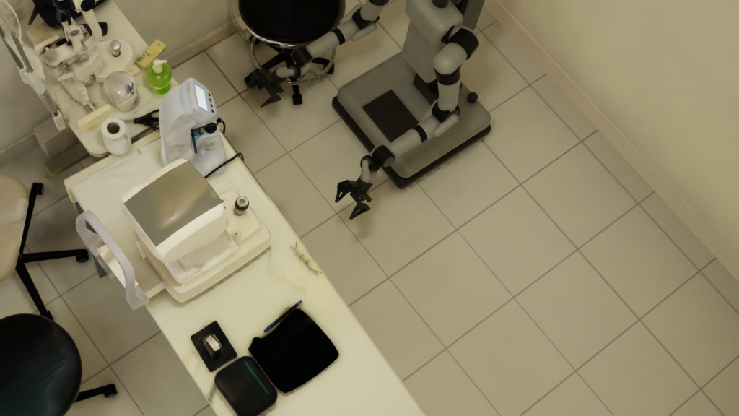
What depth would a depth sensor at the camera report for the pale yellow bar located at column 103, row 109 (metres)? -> roughly 3.34 m
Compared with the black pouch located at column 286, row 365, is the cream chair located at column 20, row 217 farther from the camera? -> yes
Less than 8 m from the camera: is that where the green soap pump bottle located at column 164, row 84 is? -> yes
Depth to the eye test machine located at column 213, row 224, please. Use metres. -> roughly 2.82 m
